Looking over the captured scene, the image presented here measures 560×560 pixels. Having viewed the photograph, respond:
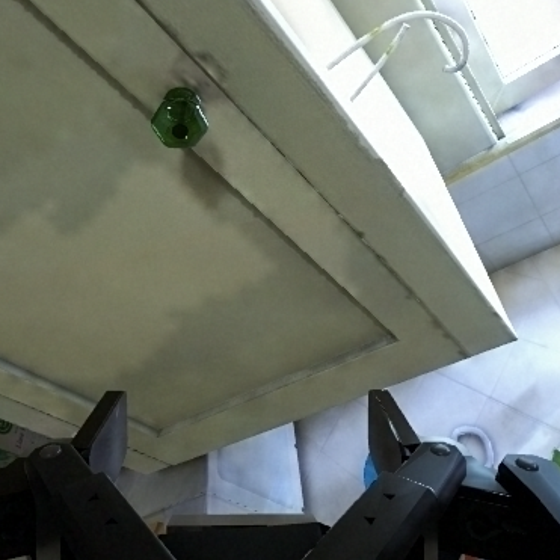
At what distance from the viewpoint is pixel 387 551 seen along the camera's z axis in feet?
0.309

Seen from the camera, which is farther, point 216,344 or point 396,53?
point 396,53

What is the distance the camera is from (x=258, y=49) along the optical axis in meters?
0.248

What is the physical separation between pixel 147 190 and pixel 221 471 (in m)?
0.539

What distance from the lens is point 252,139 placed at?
0.963 feet

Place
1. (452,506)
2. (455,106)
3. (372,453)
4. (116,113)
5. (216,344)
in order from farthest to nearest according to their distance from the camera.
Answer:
(455,106) > (216,344) > (116,113) > (372,453) > (452,506)

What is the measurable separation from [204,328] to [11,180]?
211 mm

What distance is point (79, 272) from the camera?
15.46 inches

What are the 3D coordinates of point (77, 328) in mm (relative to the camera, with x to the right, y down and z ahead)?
(-181, 41, 451)

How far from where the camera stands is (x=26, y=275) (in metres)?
0.392

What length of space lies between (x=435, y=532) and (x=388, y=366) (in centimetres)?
40.6

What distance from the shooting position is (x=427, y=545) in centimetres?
11.0

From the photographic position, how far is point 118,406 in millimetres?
162

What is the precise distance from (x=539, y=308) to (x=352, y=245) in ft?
1.952

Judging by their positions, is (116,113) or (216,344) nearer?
(116,113)

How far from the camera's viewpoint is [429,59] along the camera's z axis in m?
0.594

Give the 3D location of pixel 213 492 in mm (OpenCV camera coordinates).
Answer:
(-93, 283, 731)

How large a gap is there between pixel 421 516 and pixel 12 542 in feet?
0.300

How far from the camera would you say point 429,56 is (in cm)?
59.1

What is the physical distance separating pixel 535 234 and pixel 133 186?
2.406 ft

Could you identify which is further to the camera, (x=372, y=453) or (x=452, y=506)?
(x=372, y=453)

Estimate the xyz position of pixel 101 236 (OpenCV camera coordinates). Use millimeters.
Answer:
(-132, -33, 363)

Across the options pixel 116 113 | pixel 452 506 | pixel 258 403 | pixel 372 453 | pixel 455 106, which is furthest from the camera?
pixel 455 106
